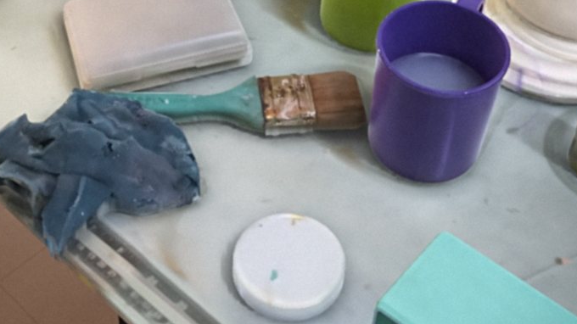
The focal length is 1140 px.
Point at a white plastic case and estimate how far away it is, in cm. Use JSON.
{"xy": [108, 58], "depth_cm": 81.2}
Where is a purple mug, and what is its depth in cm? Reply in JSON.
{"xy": [460, 61], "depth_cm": 78.4}
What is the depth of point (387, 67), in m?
0.716
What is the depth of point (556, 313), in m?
0.504
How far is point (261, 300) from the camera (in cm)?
68.1
